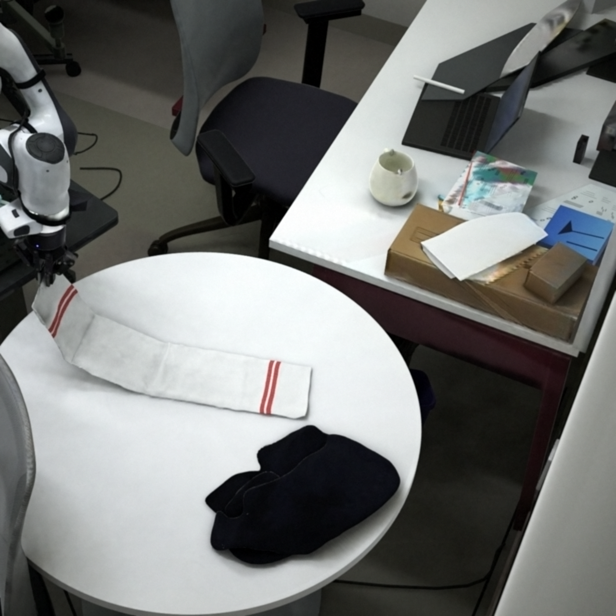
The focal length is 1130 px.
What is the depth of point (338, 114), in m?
3.374
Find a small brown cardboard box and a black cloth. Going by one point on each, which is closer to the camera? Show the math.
Small brown cardboard box: at (560, 269), depth ≈ 246.5 cm
Black cloth: at (269, 512), depth ≈ 211.5 cm
Depths: 211.5 < 246.5
Closer: black cloth
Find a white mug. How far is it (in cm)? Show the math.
Position in the image: (398, 188)
Edges: (385, 204), (403, 152)
Apparent span = √((403 − 385)² + (204 − 152)²) = 55 px
Actual span ≈ 13.4 cm
Distance from the camera = focal length × actual span ÷ apparent span = 1130 × 13.4 ÷ 55 = 275.3 cm
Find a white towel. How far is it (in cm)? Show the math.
Position in the image: (261, 381)
Edges: (32, 308), (306, 410)
Apparent span = √((306 − 32)² + (410 − 308)²) = 292 px
Actual span ≈ 59.0 cm
Distance from the camera = focal length × actual span ÷ apparent span = 1130 × 59.0 ÷ 292 = 228.3 cm
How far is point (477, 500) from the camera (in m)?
3.086
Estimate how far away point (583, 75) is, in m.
3.186
